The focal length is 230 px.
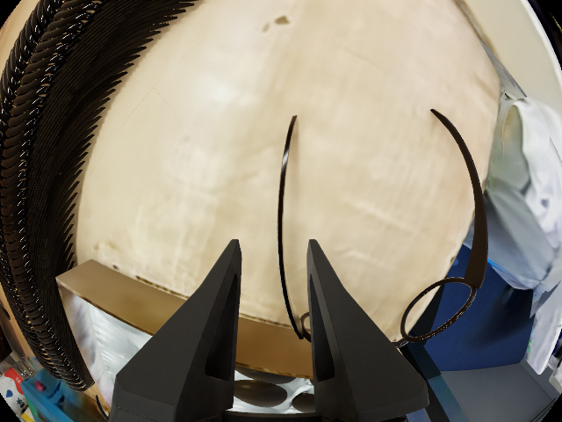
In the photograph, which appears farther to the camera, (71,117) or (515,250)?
(515,250)

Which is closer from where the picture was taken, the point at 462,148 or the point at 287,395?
the point at 462,148

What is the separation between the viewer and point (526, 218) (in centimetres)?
12.1

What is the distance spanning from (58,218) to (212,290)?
0.177m

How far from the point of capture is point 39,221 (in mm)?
115

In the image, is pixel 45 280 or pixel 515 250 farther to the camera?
pixel 515 250

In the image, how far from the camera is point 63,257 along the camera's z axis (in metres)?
0.143

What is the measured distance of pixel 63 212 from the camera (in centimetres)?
13.3

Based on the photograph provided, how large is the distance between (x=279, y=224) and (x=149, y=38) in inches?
6.38

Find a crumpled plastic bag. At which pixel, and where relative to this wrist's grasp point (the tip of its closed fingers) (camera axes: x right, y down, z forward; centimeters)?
[518,178], offset (19.1, -4.3, 0.5)

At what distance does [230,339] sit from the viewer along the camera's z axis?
0.281 feet

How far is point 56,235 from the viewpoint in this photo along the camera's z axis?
0.132m

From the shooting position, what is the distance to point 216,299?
2.62 inches

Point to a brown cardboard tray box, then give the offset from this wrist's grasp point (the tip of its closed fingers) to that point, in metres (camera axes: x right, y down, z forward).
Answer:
[132,300], offset (-0.105, 0.048, 0.029)

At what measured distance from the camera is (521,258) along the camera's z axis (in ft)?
0.544

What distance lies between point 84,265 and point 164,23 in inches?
7.98

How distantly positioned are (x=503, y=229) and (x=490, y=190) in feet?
0.191

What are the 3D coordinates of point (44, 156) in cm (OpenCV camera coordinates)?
(-17.7, -4.1, 10.3)

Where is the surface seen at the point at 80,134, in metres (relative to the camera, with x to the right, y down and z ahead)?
(-0.151, -0.057, 0.121)
